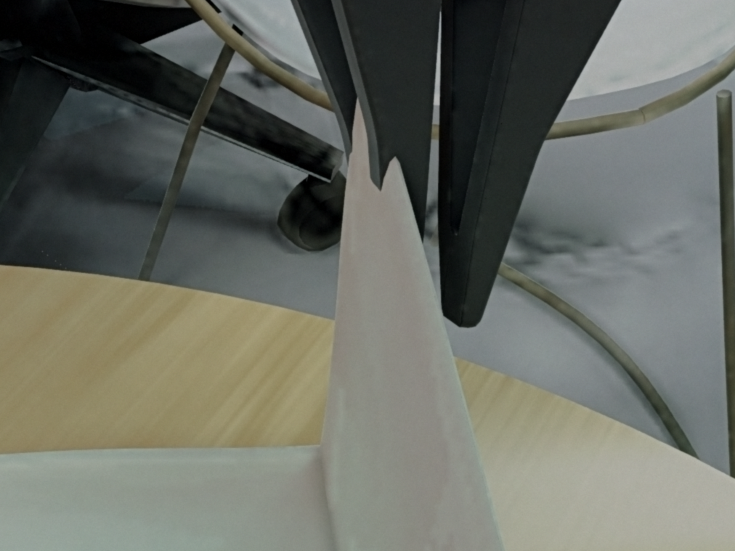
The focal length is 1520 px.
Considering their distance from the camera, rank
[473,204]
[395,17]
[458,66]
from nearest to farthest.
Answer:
1. [395,17]
2. [473,204]
3. [458,66]

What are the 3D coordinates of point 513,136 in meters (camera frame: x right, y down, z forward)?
(0.022, -0.021, 0.230)

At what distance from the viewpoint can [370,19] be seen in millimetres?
217

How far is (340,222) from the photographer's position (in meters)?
1.509

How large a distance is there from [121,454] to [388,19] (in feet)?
0.380

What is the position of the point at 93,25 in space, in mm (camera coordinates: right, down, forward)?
(-278, -253, 1546)

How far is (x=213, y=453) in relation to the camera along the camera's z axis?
298 millimetres

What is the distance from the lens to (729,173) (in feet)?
3.555

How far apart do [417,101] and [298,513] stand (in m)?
0.099

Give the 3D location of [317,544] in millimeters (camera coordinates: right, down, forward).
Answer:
(-9, 50, 286)

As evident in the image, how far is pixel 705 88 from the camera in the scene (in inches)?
37.57

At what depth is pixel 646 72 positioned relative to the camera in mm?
943

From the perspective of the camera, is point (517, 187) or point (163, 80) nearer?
point (517, 187)

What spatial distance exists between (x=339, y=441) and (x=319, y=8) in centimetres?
7.8

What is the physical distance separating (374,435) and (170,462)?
6.4 centimetres

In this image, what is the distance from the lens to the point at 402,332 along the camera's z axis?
0.726ft

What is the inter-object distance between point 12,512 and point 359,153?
9.6 centimetres

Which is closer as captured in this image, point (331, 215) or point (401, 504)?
point (401, 504)

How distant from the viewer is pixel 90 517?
0.283 metres

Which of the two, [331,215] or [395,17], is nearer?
[395,17]

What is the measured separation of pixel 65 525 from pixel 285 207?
122.4cm

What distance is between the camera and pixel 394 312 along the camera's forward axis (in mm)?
226

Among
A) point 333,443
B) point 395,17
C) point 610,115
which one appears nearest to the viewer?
point 395,17
